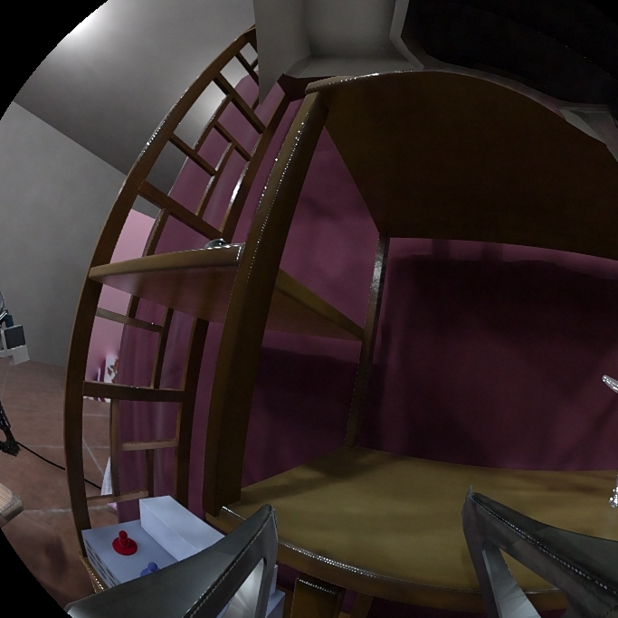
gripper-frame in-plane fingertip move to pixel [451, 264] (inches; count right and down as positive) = (5.6, -4.4)
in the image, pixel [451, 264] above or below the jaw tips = above
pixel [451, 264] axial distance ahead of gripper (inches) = 12.5
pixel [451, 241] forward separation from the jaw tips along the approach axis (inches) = 12.9
